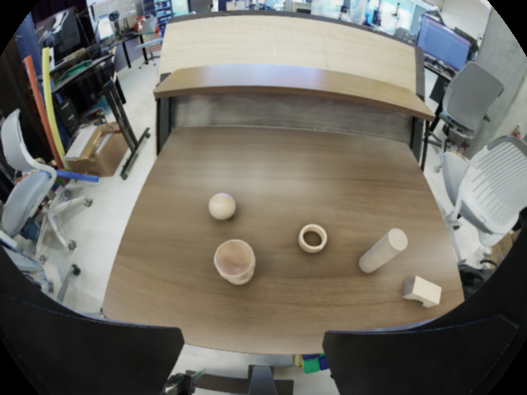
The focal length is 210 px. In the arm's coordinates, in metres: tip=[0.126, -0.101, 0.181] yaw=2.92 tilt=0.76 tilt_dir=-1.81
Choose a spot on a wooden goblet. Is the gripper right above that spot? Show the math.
Wooden goblet: pixel (231, 268)
Going straight down, the gripper lands at: (257, 331)
Offset right in the picture ≈ -0.032 m
Offset up in the picture ≈ 0.079 m
Picture right, in the arm's axes = (cos(yaw), sin(yaw)) = (cos(2.92), sin(2.92)) = (-0.976, 0.220)
Picture up, in the arm's axes = (-sin(yaw), cos(yaw)) = (-0.220, -0.976)
Move = offset right * picture right + offset up * picture up = -0.032 * (-0.976, 0.220) + 0.079 * (-0.220, -0.976) = (0.014, -0.084) m
Goal = tip + move = (0.126, -0.101) + (0.014, -0.084) = (0.140, -0.185) m
Length of the move = sqrt(0.014^2 + (-0.084)^2) = 0.085 m
Lined up (within 0.02 m)? 0.085 >= 0.02, so no
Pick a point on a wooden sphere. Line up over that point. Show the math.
Wooden sphere: pixel (225, 203)
Going straight down, the gripper lands at: (257, 331)
Offset right in the picture ≈ -0.048 m
Offset up in the picture ≈ 0.174 m
Picture right, in the arm's axes = (cos(yaw), sin(yaw)) = (cos(2.92), sin(2.92)) = (-0.976, 0.220)
Picture up, in the arm's axes = (-sin(yaw), cos(yaw)) = (-0.220, -0.976)
Move = offset right * picture right + offset up * picture up = -0.048 * (-0.976, 0.220) + 0.174 * (-0.220, -0.976) = (0.009, -0.180) m
Goal = tip + move = (0.126, -0.101) + (0.009, -0.180) = (0.135, -0.281) m
Length of the move = sqrt(0.009^2 + (-0.180)^2) = 0.180 m
Already lined up (within 0.02 m)? 0.180 >= 0.02, so no
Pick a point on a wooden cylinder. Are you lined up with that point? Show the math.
Wooden cylinder: pixel (396, 235)
Going straight down, the gripper lands at: (257, 331)
Offset right in the picture ≈ 0.165 m
Offset up in the picture ≈ 0.091 m
Picture right, in the arm's axes = (cos(yaw), sin(yaw)) = (cos(2.92), sin(2.92)) = (-0.976, 0.220)
Picture up, in the arm's axes = (-sin(yaw), cos(yaw)) = (-0.220, -0.976)
Move = offset right * picture right + offset up * picture up = 0.165 * (-0.976, 0.220) + 0.091 * (-0.220, -0.976) = (-0.181, -0.053) m
Goal = tip + move = (0.126, -0.101) + (-0.181, -0.053) = (-0.055, -0.154) m
Length of the move = sqrt((-0.181)^2 + (-0.053)^2) = 0.189 m
Lined up (within 0.02 m)? 0.189 >= 0.02, so no
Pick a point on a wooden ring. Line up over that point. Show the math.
Wooden ring: pixel (305, 246)
Going straight down, the gripper lands at: (257, 331)
Offset right in the picture ≈ 0.067 m
Offset up in the picture ≈ 0.117 m
Picture right, in the arm's axes = (cos(yaw), sin(yaw)) = (cos(2.92), sin(2.92)) = (-0.976, 0.220)
Picture up, in the arm's axes = (-sin(yaw), cos(yaw)) = (-0.220, -0.976)
Move = offset right * picture right + offset up * picture up = 0.067 * (-0.976, 0.220) + 0.117 * (-0.220, -0.976) = (-0.091, -0.099) m
Goal = tip + move = (0.126, -0.101) + (-0.091, -0.099) = (0.035, -0.200) m
Length of the move = sqrt((-0.091)^2 + (-0.099)^2) = 0.134 m
Already lined up (within 0.02 m)? 0.134 >= 0.02, so no
